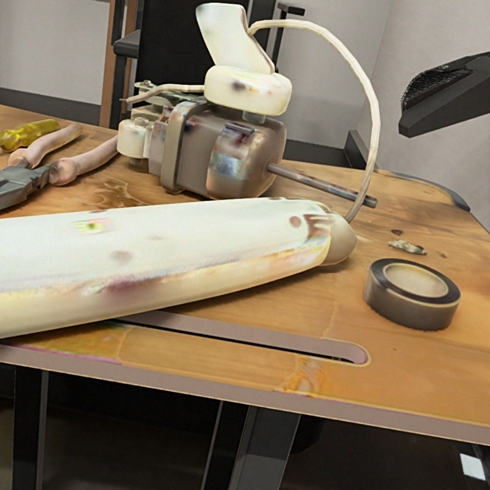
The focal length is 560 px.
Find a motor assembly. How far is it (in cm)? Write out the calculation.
Position in the image: (196, 151)
Edges: (160, 177), (290, 95)
Apparent size = sqrt((290 - 160)^2 + (177 - 95)^2) = 154 px
True size: about 11.9 cm
Distance = focal length * true size / apparent size = 560 * 11.9 / 154 = 43.3 cm
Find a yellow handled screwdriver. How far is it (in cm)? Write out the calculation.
Position in the image: (6, 140)
Edges: (2, 130), (8, 151)
Apparent size = sqrt((8 - 2)^2 + (151 - 130)^2) = 22 px
True size: about 1.8 cm
Distance = focal length * true size / apparent size = 560 * 1.8 / 22 = 45.8 cm
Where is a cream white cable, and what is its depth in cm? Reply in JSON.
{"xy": [340, 46], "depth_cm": 39.6}
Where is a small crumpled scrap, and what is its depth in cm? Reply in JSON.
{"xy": [402, 244], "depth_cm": 42.9}
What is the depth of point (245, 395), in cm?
26.2
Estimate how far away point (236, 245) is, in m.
0.303
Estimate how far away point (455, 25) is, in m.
1.570
